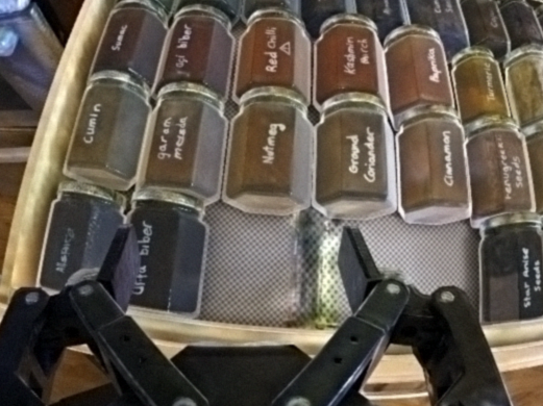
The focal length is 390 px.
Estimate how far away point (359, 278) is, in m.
0.133
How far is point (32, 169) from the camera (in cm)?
31.5
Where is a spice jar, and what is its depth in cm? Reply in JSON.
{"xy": [274, 185], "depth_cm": 30.9}
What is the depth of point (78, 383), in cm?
95.9
